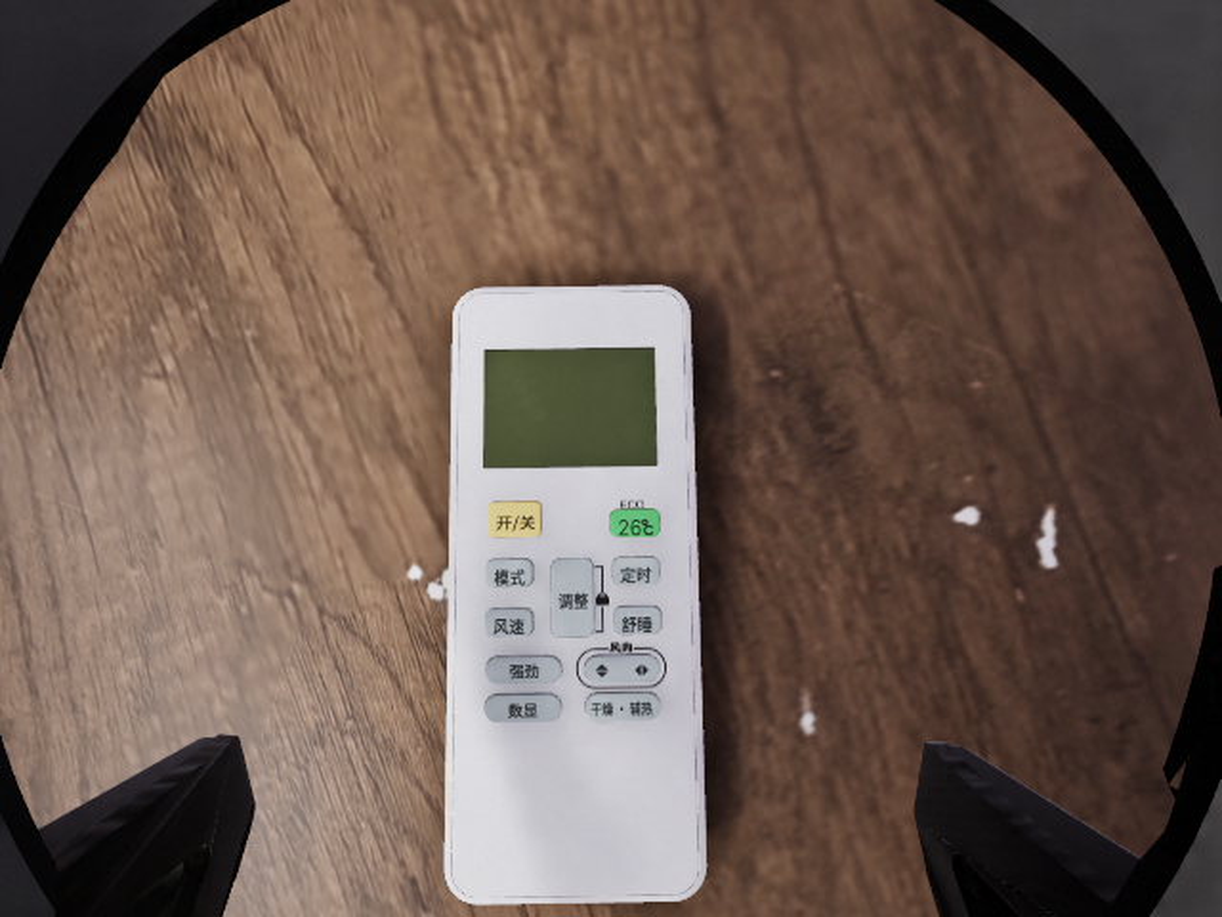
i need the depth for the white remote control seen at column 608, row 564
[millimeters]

Somewhere near 154 millimeters.

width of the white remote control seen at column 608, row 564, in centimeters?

Roughly 5.3 centimeters.

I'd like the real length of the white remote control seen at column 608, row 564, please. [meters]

It measures roughly 0.129 meters.

